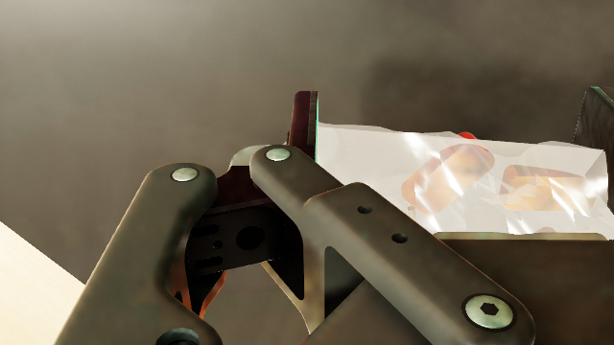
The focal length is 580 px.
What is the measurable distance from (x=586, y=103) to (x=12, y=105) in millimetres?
200

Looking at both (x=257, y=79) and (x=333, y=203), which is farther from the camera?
(x=257, y=79)

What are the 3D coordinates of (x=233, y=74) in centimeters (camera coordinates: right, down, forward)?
(-2.7, -3.6, 21.4)

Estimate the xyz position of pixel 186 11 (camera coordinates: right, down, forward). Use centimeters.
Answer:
(-4.2, -5.6, 20.2)

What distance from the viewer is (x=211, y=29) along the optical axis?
0.673 feet

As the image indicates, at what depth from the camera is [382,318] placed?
0.272 ft

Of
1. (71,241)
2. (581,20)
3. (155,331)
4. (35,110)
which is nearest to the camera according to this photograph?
(155,331)

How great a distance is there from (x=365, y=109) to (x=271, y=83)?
0.036 m

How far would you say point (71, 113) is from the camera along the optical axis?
22.4cm

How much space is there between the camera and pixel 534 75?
21.0 centimetres

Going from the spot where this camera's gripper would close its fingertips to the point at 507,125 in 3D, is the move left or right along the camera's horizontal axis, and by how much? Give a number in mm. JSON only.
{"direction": "right", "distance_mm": 37}

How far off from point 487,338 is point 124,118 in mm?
184

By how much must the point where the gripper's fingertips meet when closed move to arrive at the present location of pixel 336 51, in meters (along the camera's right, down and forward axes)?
(-0.029, -0.025, 0.038)

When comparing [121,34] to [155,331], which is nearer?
[155,331]

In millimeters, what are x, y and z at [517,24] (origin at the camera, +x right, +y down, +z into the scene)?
(73, -51, 201)

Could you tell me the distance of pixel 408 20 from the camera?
0.201 metres

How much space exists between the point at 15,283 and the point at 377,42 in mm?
1225

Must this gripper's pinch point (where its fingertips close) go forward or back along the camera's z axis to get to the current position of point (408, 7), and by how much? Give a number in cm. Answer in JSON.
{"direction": "forward", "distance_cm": 3.0}

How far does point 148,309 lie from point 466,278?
45 mm

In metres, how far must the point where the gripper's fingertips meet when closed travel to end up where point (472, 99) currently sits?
0.052

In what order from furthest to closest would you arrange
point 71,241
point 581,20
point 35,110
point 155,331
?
1. point 71,241
2. point 35,110
3. point 581,20
4. point 155,331

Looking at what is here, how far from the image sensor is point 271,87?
21.6 centimetres

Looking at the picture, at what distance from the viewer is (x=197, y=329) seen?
0.260 ft

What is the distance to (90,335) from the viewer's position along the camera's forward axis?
7.8cm

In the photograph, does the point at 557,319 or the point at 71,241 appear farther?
the point at 71,241

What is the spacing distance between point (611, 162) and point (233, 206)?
0.307 feet

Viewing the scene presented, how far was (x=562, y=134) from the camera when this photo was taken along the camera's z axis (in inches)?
8.73
